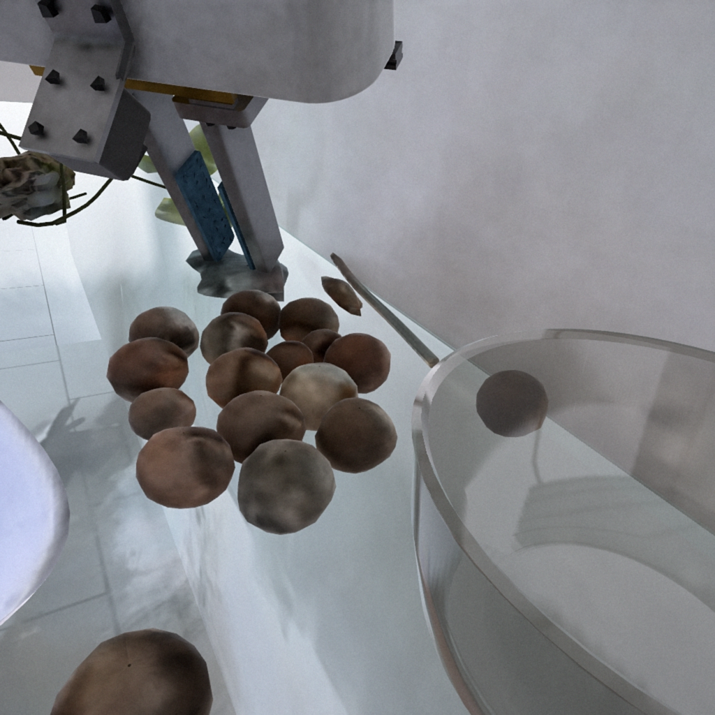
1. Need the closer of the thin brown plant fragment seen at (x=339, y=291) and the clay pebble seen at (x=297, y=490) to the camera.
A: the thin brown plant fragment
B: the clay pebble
B
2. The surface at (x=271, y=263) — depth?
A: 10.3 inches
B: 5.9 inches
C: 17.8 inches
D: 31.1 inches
A
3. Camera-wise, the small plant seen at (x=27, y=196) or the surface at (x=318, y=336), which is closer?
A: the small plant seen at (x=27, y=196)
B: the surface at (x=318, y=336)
B
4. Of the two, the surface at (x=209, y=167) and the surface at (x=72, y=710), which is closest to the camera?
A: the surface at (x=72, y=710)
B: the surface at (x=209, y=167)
A
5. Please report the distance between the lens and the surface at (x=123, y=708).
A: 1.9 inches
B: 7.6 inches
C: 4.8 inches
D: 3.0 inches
D
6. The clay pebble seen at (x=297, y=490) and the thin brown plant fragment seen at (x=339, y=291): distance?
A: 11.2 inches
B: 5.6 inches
B
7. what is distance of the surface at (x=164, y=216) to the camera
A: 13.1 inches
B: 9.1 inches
A
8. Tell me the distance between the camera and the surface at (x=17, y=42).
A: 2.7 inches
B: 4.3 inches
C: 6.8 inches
C
